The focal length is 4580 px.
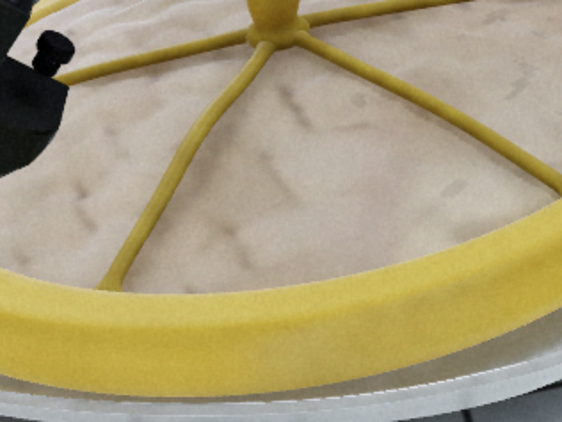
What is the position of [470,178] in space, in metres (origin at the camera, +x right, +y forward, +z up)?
(0.045, 1.085, 0.008)

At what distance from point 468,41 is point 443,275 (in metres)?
0.097

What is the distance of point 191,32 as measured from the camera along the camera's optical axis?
1154 millimetres

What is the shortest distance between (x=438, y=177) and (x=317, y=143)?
1.26 inches

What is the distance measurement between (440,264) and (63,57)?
0.349 metres

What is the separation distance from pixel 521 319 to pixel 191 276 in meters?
0.078

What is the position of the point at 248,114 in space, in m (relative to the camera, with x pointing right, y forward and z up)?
(-0.008, 1.109, 0.023)

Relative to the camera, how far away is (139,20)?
1173mm

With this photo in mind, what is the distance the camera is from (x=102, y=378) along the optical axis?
3.495 feet

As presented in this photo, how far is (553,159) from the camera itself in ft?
3.589

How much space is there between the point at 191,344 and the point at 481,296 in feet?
0.222

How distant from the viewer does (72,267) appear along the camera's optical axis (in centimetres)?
108.3

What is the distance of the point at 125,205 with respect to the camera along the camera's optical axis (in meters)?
1.095

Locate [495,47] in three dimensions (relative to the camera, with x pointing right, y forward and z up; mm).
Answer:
(53, 1130, 40)

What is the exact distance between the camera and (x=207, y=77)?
1126 mm

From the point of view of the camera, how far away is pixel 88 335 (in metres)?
1.061

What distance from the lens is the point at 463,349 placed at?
1.082 metres

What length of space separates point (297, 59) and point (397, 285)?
3.67 inches
